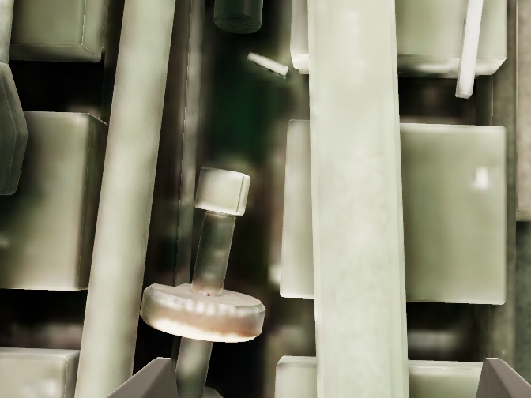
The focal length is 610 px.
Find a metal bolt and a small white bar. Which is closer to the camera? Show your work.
Metal bolt: pixel (224, 316), depth ≈ 15.2 cm
Small white bar: pixel (284, 72), depth ≈ 18.6 cm
Depths: 15.2 < 18.6
Answer: metal bolt
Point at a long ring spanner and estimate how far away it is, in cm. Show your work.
Location: (146, 65)
Endpoints: (104, 163), (155, 170)
Apparent size = √((155 - 104)² + (170 - 163)²) = 51 px
Actual size ≈ 1.3 cm
Depth = focal length × actual size / apparent size = 610 × 1.3 / 51 = 15.5 cm
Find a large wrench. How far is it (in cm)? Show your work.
Location: (347, 241)
Endpoints: (312, 213), (402, 210)
Apparent size = √((402 - 312)² + (213 - 210)²) = 90 px
Actual size ≈ 2.2 cm
Depth = focal length × actual size / apparent size = 610 × 2.2 / 90 = 14.9 cm
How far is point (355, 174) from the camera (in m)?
0.144
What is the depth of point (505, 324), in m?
0.161
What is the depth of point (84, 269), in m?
0.156
